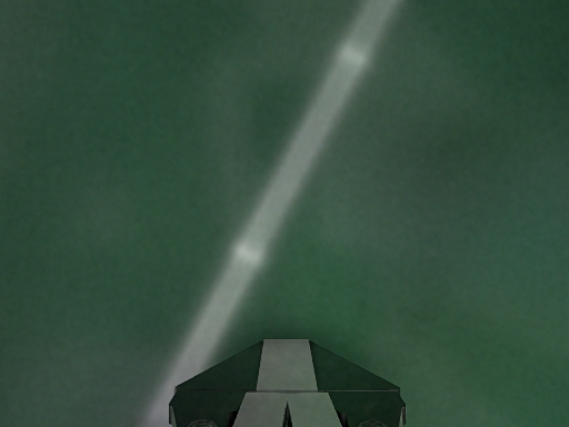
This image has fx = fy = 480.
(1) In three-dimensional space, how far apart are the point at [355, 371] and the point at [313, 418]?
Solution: ~2.6 centimetres
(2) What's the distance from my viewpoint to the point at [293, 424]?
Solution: ~7.8 centimetres
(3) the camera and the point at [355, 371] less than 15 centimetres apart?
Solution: Yes
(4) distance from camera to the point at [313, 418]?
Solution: ~8.0 centimetres
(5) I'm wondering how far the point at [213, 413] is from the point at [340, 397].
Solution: ~2.4 centimetres
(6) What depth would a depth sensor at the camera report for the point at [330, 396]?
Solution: ~9.1 centimetres
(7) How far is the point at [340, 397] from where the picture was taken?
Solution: ~9.1 centimetres
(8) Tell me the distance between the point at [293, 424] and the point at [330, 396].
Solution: ~1.5 centimetres
